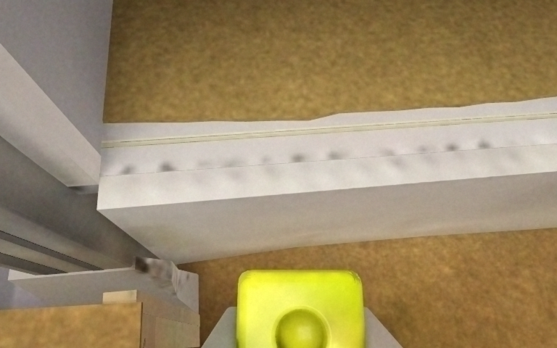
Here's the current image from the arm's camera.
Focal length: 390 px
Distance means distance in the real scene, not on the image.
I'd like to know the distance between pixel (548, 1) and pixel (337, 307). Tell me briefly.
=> Estimated: 31.4 centimeters.
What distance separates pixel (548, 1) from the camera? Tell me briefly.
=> 29.5 centimeters.
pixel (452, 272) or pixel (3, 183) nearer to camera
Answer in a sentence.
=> Pixel (3, 183) is closer to the camera.
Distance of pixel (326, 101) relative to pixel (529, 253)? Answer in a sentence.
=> I'd say 37.2 centimeters.
